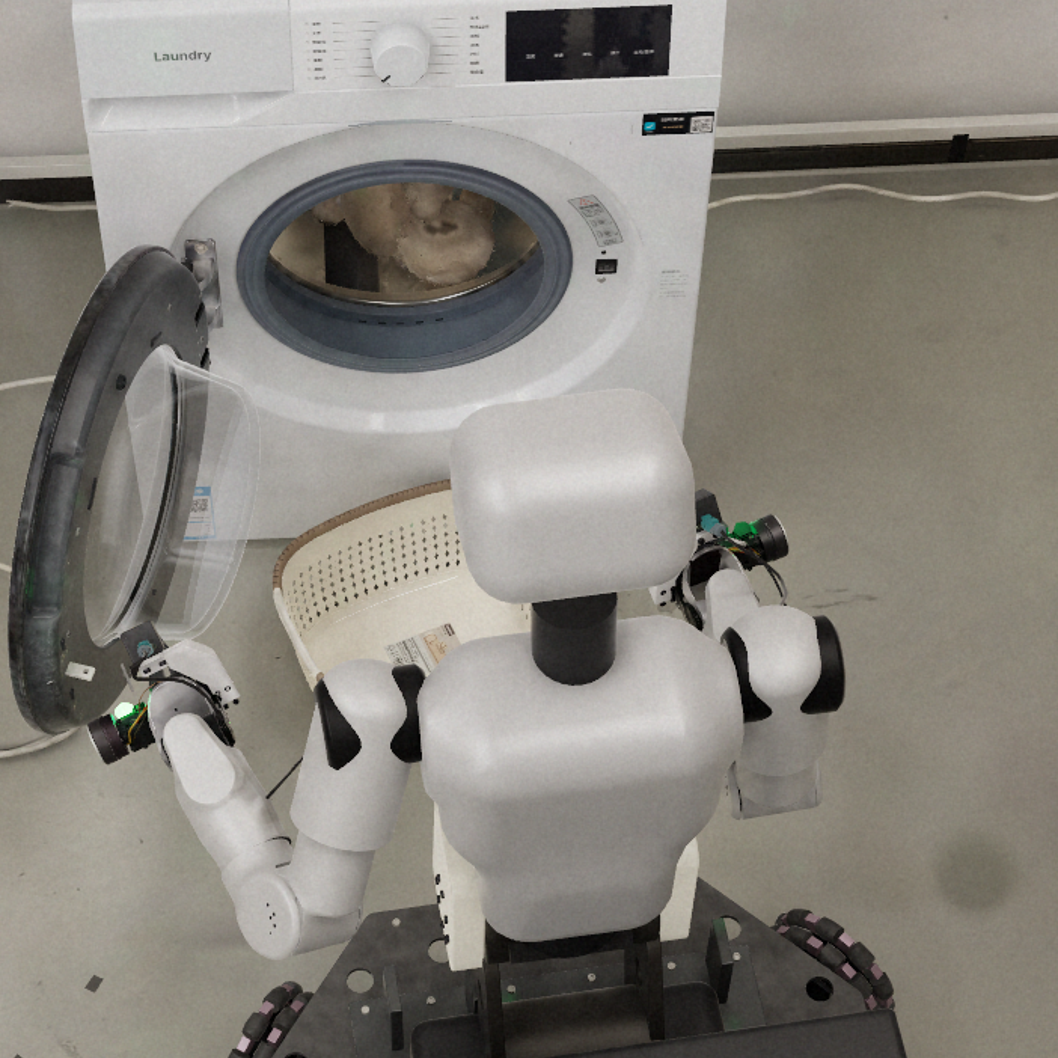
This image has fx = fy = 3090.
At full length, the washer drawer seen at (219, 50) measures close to 0.2m.
